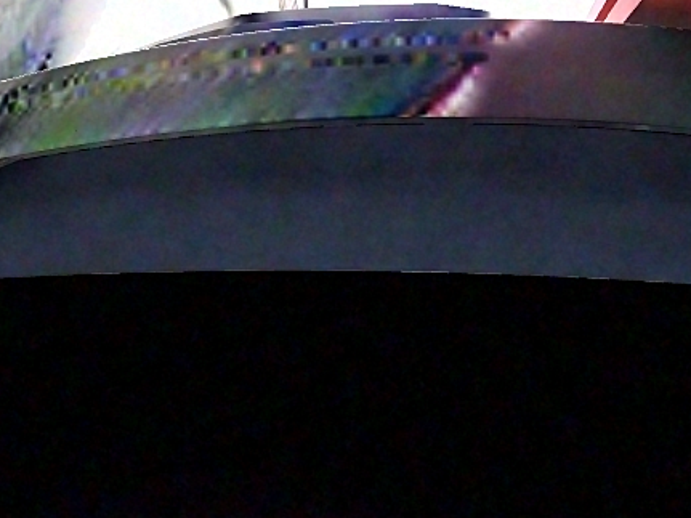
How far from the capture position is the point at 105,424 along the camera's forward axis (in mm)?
692

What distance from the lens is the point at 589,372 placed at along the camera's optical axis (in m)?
0.550

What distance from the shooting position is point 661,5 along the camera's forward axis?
0.624ft

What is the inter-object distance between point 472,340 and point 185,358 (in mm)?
290

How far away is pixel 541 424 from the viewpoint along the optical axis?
56.6 cm

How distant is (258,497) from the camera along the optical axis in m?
0.653

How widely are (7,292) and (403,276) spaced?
0.467 metres

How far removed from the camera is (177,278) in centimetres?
64.3

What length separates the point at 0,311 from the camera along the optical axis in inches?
28.05

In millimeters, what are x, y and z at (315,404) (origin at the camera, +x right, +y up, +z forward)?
(-30, -140, 622)

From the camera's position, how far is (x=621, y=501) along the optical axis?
55.4 centimetres

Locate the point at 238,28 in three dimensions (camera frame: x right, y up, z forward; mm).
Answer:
(-41, 86, 233)

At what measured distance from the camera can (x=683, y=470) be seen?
21.04 inches

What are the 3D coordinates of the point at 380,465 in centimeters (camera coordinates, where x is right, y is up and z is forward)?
(3.3, -20.0, 61.2)
